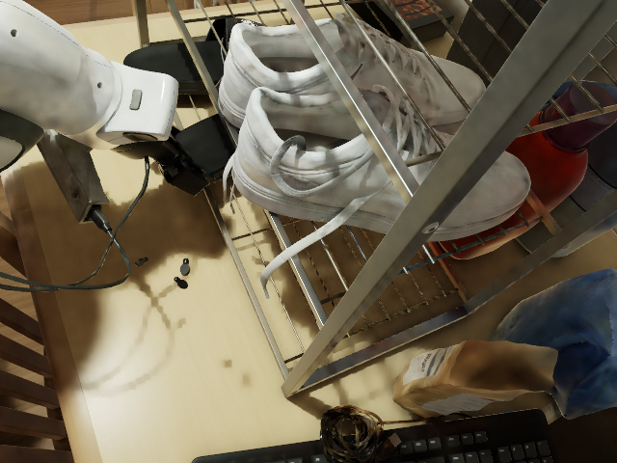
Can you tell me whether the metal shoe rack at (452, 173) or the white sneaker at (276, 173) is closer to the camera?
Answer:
the metal shoe rack
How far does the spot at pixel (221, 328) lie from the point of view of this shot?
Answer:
605 millimetres
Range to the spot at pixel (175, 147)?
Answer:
580 millimetres
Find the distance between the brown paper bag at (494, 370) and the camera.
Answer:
433 millimetres
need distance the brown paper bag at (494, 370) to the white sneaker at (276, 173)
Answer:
269 millimetres
